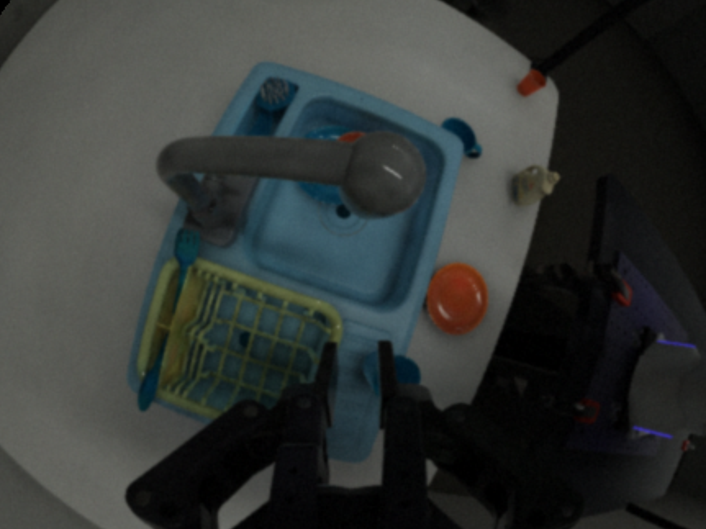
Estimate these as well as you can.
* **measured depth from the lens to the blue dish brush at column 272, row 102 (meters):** 0.291
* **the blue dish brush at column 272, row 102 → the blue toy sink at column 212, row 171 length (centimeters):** 21.7
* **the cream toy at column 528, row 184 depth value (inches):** 16.4
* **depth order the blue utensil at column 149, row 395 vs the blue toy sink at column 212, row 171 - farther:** blue utensil
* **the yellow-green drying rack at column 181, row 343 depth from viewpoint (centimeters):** 27.4
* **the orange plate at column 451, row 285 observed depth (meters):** 0.416
